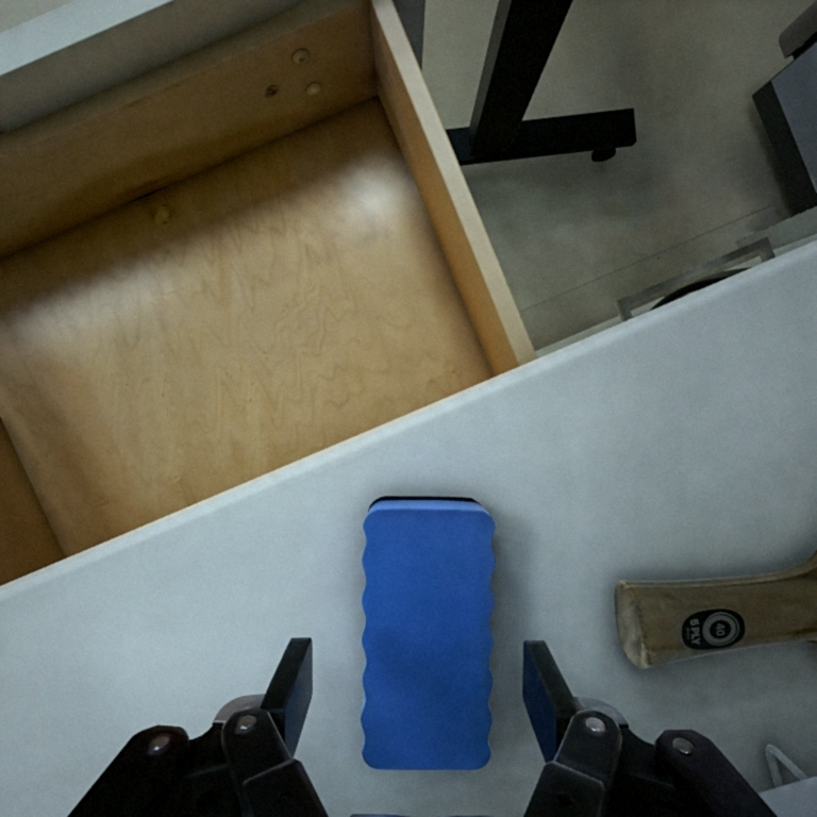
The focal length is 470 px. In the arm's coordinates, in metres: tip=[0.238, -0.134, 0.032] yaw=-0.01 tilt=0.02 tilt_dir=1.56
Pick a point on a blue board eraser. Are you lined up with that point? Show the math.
Blue board eraser: at (410, 589)
Going straight down, the gripper lands at: (415, 627)
Offset right in the picture ~ -0.002 m
Offset up in the picture ~ 0.015 m
Picture right, in the arm's axes = (cos(yaw), sin(yaw)) = (cos(-0.01), sin(-0.01)) = (1.000, -0.010)
Picture up, in the arm's axes = (-sin(yaw), cos(yaw)) = (0.010, 1.000)
Move = offset right * picture right + offset up * picture up = -0.002 * (1.000, -0.010) + 0.015 * (0.010, 1.000) = (-0.002, 0.015) m
New position = tip + move = (0.238, -0.134) + (-0.002, 0.015) = (0.236, -0.119) m
Distance to move = sqrt((-0.002)**2 + 0.015**2) = 0.015 m
Lined up (within 0.02 m)? 0.015 < 0.02, so yes
